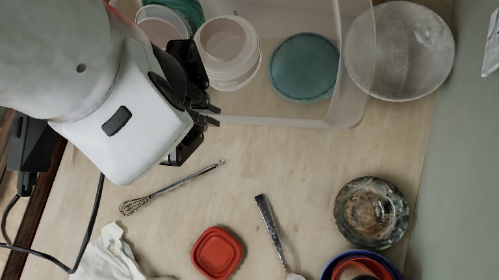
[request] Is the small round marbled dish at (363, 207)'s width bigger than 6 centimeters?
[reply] yes
